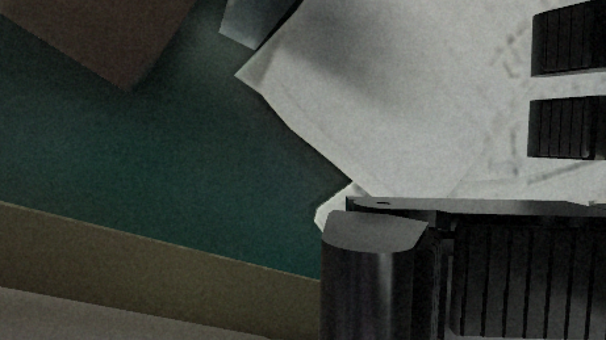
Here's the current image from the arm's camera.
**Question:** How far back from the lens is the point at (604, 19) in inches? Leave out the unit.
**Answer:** 5.0

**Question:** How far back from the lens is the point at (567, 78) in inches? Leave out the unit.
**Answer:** 13.5

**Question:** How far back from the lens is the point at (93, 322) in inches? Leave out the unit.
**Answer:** 40.6

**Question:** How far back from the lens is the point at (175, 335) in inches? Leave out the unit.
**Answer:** 45.8

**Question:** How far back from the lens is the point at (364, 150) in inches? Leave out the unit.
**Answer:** 11.1

